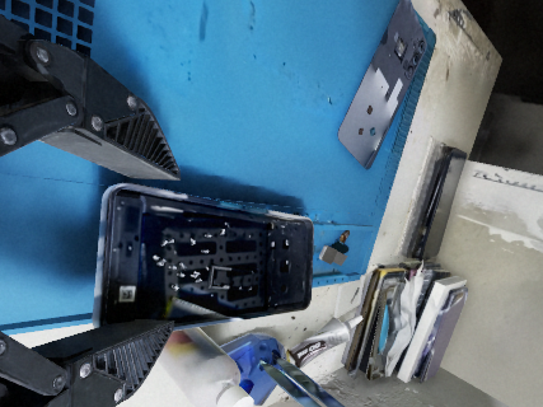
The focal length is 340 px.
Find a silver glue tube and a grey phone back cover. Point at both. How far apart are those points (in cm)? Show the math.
Silver glue tube: pixel (337, 333), depth ≈ 40.2 cm
Grey phone back cover: pixel (397, 52), depth ≈ 33.5 cm
Difference across the image ≈ 29.8 cm
Depth difference = 40.2 - 33.5 = 6.7 cm
Distance = sqrt(difference across the image^2 + depth difference^2) = sqrt(29.8^2 + 6.7^2) = 30.5 cm
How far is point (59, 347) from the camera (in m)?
0.118
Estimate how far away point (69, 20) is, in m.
0.159
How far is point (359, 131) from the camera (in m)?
0.333
